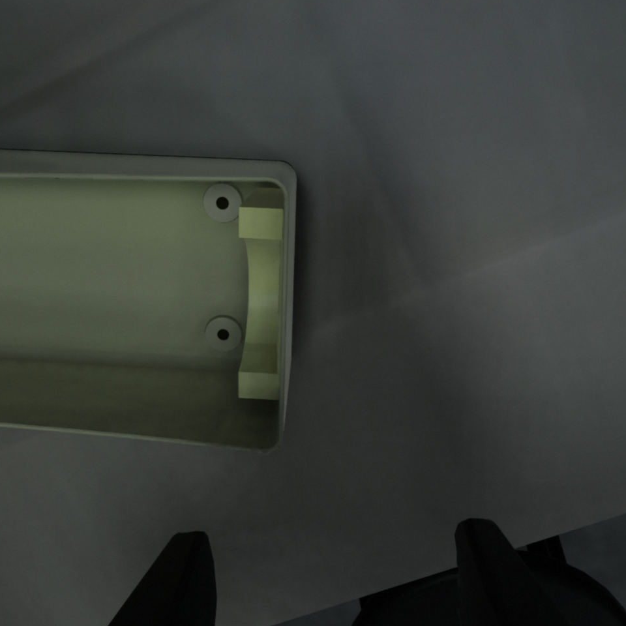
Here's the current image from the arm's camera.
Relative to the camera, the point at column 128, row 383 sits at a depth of 240 millimetres.
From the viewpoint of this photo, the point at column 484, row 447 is 273 millimetres away.
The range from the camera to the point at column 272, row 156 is 239 millimetres.
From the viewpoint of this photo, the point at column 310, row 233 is 247 millimetres away.
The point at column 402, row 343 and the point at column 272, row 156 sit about 90 millimetres from each other.
